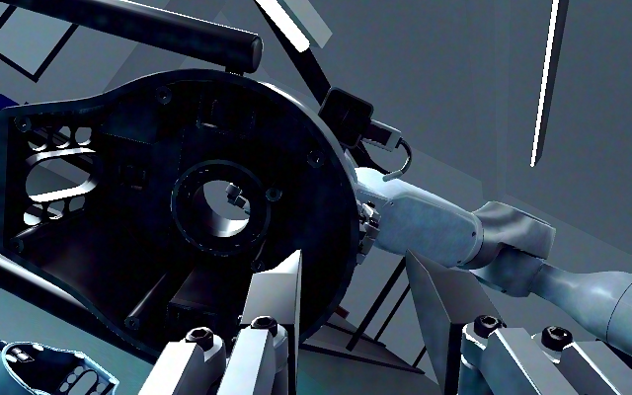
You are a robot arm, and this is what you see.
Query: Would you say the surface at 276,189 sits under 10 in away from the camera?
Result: yes
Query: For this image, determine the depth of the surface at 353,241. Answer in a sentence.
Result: From the lens, the surface at 353,241 is about 7.8 in away.
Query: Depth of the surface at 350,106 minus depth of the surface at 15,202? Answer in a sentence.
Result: Taking the surface at 15,202 as the reference, the surface at 350,106 is farther away by 9.5 in.
